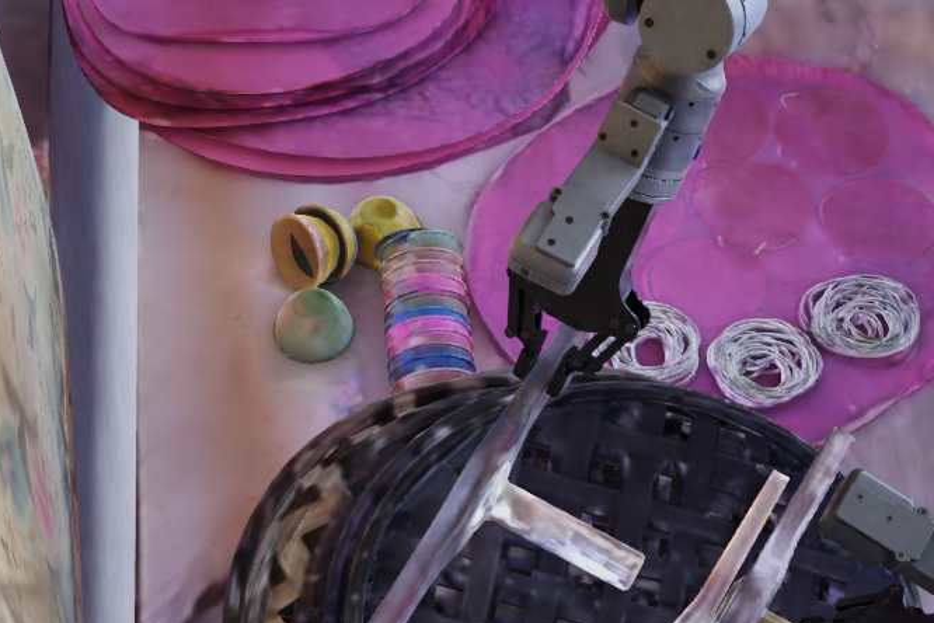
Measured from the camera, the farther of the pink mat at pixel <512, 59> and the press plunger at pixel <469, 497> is the pink mat.
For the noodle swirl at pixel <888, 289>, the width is 8 centimetres.
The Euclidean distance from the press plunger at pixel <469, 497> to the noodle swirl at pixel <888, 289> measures 45 centimetres.
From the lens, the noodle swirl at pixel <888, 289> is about 196 centimetres away.
